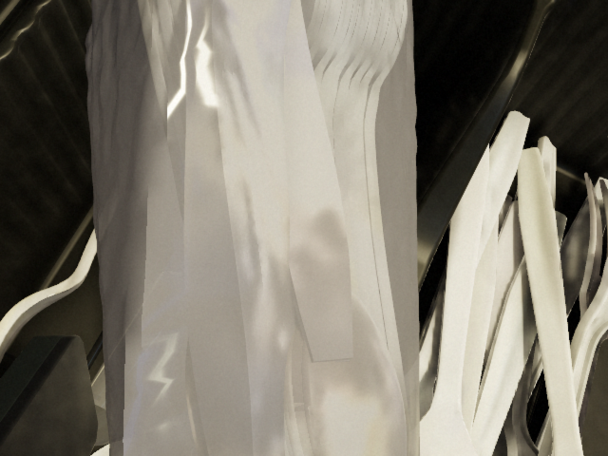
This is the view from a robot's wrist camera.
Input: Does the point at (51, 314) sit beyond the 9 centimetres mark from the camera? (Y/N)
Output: Y.
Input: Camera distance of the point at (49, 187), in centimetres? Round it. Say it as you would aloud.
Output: Nineteen centimetres.
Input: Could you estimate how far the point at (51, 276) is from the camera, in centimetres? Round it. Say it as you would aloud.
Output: Twenty-one centimetres.
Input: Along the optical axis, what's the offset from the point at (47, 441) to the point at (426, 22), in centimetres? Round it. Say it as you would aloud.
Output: Thirteen centimetres.
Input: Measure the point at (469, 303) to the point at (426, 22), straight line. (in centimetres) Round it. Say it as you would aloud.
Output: Ten centimetres.
